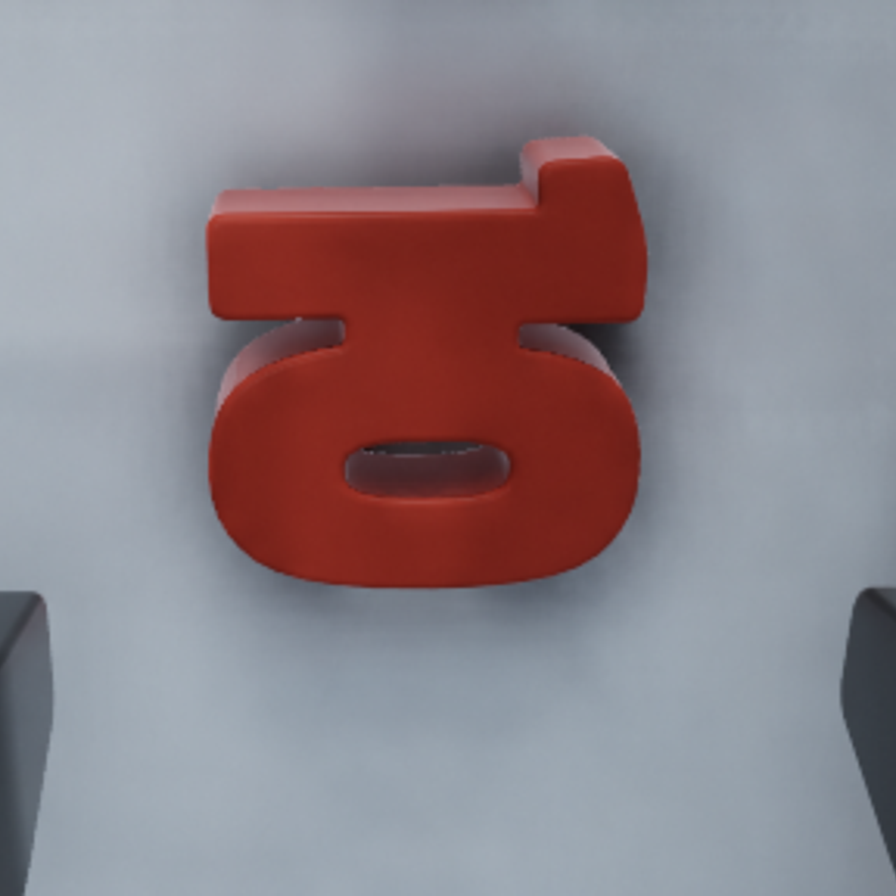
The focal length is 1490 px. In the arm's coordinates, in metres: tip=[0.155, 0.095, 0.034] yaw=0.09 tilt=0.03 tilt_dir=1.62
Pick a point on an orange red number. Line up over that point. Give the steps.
Orange red number: at (552, 496)
Where the gripper would land: (426, 526)
Offset right in the image ≈ 0.010 m
Offset up in the image ≈ 0.003 m
Image right, in the arm's axes = (cos(yaw), sin(yaw)) = (cos(0.09), sin(0.09)) = (0.996, 0.090)
Image up, in the arm's axes = (-sin(yaw), cos(yaw)) = (-0.090, 0.996)
Move = offset right * image right + offset up * image up = 0.010 * (0.996, 0.090) + 0.003 * (-0.090, 0.996) = (0.010, 0.004) m
Target = tip + move = (0.155, 0.095) + (0.010, 0.004) = (0.165, 0.099) m
Distance to move = sqrt(0.010^2 + 0.004^2) = 0.011 m
Lined up to begin with (within 0.02 m)? 0.011 < 0.02, so yes
